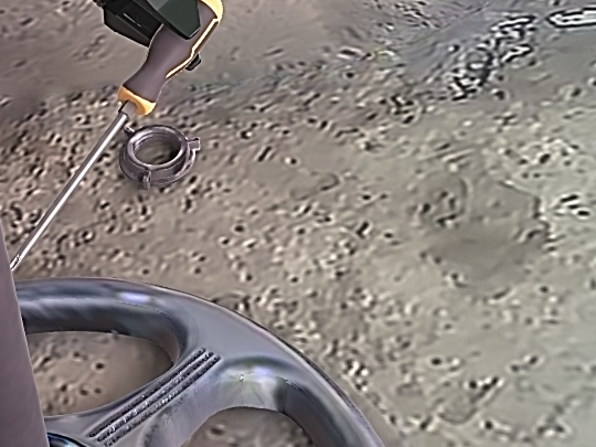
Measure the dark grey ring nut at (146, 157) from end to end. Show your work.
Physical size ≈ 5.5 cm
Opposite edges: (119, 157), (195, 157)
Apparent size = 195 - 119 = 76 px
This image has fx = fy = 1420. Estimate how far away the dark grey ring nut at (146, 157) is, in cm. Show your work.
Depth = focal length * physical size / apparent size = 1420 * 5.5 / 76 = 102.8 cm
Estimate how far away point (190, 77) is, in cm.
107.8
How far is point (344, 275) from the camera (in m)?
0.935
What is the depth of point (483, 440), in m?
0.840
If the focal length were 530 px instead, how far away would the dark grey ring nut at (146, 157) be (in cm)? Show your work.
Depth = focal length * physical size / apparent size = 530 * 5.5 / 76 = 38.4 cm
